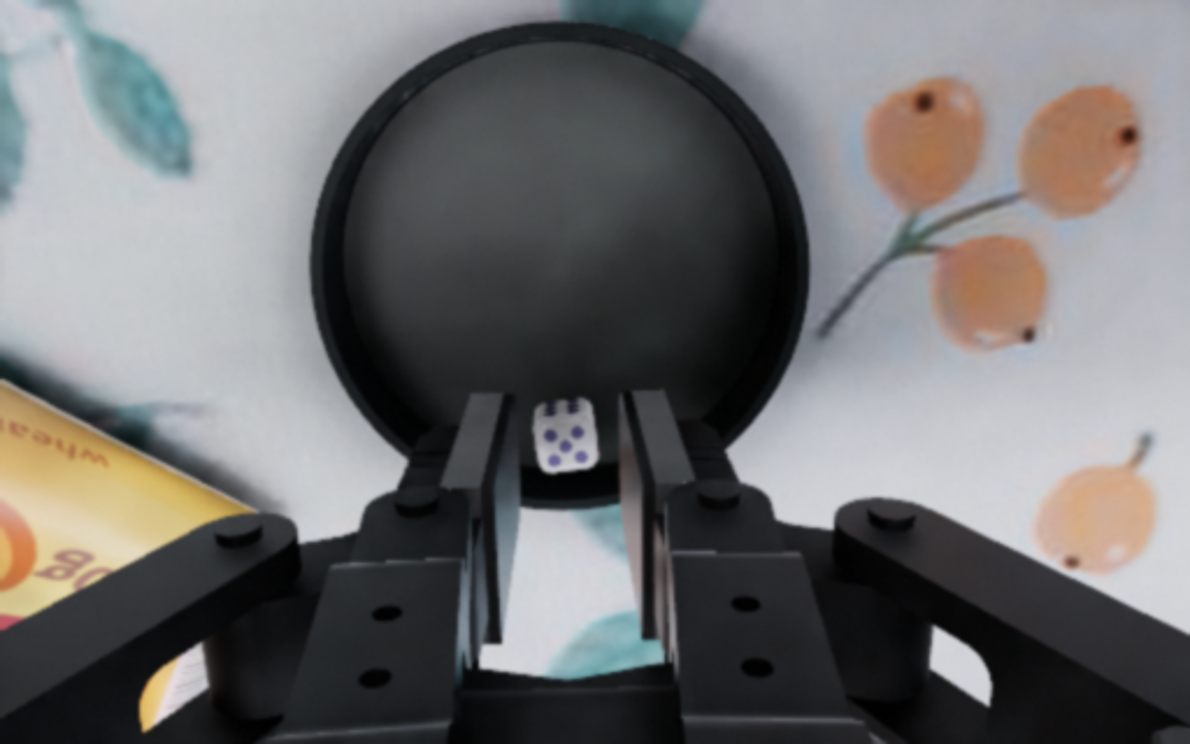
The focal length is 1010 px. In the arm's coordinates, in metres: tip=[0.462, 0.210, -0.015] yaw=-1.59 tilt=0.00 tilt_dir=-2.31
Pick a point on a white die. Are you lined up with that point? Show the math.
White die: at (558, 449)
Spot straight below the gripper: (568, 387)
Error right in the picture ≈ -0.002 m
Error up in the picture ≈ -0.008 m
Picture right, in the arm's axes = (cos(yaw), sin(yaw)) = (cos(-1.59), sin(-1.59)) = (-0.019, -1.000)
Picture up, in the arm's axes = (-sin(yaw), cos(yaw)) = (1.000, -0.019)
Move = error right × picture right + error up × picture up = -0.002 × (-0.019, -1.000) + (-0.008) × (1.000, -0.019) = (-0.008, 0.002) m
Target = tip + move = (0.462, 0.210) + (-0.008, 0.002) = (0.454, 0.212) m
Length of the move = √((-0.008)² + 0.002²) = 0.008 m
Lined up (within 0.02 m)? 0.008 < 0.02, so yes
